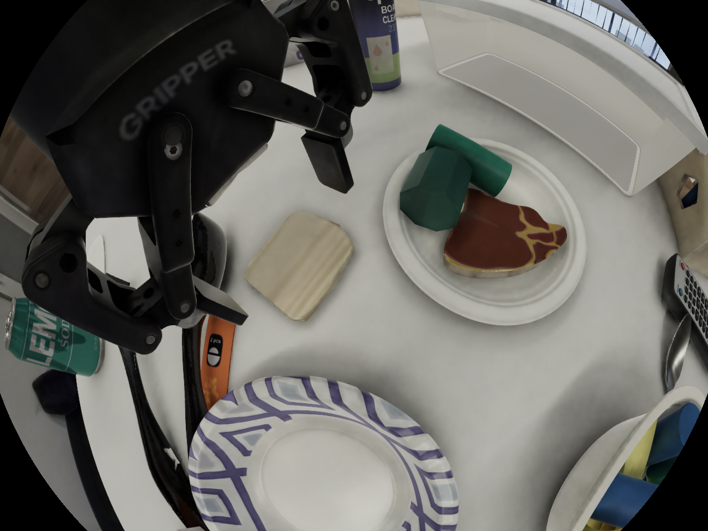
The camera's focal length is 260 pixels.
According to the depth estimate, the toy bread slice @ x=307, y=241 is 17.8 centimeters from the camera.
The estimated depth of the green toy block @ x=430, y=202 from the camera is 14.4 centimeters.
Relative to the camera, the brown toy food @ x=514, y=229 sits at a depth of 14.5 centimeters.
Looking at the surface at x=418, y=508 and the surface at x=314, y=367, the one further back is the surface at x=314, y=367.
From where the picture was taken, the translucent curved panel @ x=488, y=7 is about 12.2 centimeters away.
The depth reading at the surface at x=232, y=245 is 20.0 centimeters.
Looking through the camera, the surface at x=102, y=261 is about 23.9 centimeters away.
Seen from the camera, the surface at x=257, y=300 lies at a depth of 17.6 centimeters.
